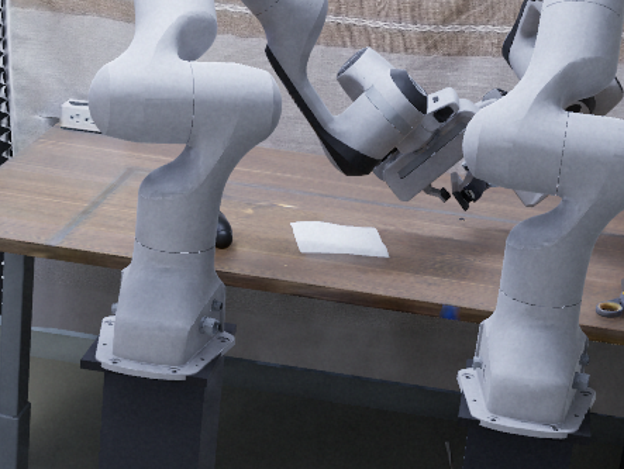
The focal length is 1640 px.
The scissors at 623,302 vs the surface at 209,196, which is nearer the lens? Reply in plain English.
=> The surface at 209,196 is nearer.
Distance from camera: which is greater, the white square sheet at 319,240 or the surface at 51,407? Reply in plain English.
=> Looks like the surface at 51,407.
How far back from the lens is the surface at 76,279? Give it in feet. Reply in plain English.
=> 11.2 feet, roughly.
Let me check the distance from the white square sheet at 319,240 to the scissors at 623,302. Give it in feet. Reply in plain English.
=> Roughly 1.7 feet in a straight line.
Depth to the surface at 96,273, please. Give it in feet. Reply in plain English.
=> 11.2 feet or so.
